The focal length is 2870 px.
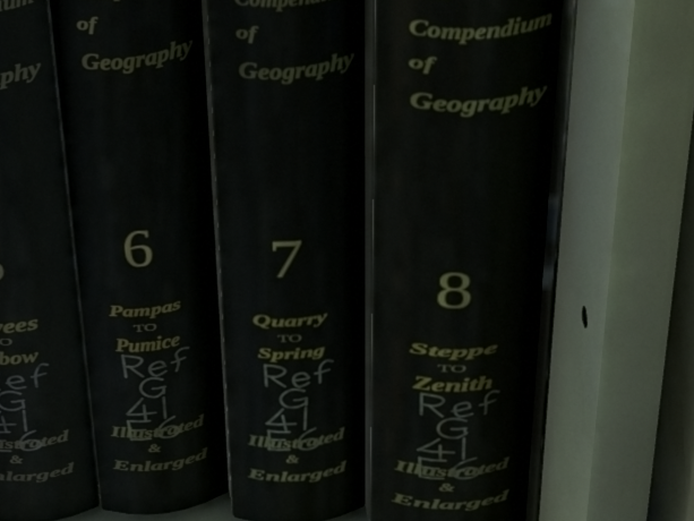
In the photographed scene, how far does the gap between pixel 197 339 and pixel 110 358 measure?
0.030 meters

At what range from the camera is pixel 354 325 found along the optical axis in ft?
3.119

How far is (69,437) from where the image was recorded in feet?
3.238

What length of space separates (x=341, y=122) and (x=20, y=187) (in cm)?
10.3

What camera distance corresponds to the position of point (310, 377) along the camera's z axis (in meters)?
0.959

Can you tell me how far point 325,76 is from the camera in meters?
0.872

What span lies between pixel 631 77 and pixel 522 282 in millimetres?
169

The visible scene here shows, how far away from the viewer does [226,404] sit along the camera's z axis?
974mm

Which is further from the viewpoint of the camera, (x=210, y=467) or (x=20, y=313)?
(x=210, y=467)

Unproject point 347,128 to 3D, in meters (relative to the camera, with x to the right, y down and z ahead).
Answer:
(0.000, -0.041, 0.890)

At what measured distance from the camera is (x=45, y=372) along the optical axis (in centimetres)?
96.0

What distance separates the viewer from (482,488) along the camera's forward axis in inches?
38.57

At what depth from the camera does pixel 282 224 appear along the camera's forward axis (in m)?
0.910

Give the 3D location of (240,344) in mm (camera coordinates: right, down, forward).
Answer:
(-35, 28, 950)

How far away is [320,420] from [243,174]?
11.4 centimetres

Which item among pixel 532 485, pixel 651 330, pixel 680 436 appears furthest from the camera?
pixel 532 485

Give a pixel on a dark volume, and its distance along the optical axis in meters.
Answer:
[135,26], 0.863 meters

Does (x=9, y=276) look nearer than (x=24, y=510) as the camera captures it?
Yes
